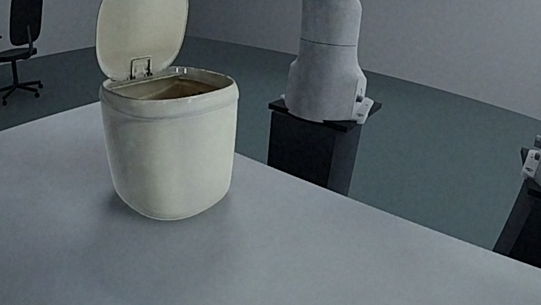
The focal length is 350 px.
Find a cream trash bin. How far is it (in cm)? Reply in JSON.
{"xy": [173, 131], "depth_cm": 28.8}
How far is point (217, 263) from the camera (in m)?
0.292
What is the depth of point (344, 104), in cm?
61.9
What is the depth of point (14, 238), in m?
0.277
